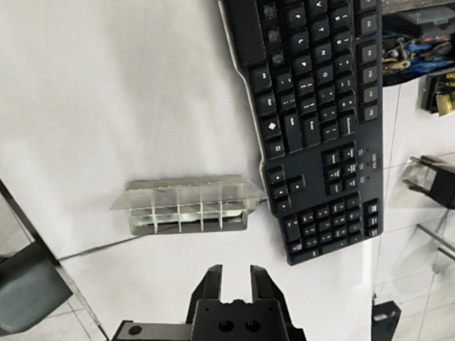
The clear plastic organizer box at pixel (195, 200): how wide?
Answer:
Around 0.062 m.
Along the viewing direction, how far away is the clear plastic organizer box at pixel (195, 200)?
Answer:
Around 0.211 m.
